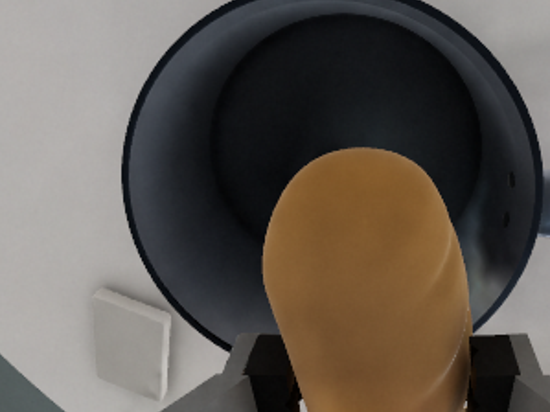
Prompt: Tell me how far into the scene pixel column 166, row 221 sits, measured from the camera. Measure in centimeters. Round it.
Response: About 22 cm

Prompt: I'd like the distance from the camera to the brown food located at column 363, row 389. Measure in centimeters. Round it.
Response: About 8 cm

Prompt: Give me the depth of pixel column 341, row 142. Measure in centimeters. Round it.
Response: About 26 cm

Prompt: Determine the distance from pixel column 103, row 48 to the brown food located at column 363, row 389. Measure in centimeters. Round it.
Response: About 26 cm

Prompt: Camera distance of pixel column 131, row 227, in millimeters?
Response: About 204 mm

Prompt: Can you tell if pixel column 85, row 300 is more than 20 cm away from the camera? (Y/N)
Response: Y

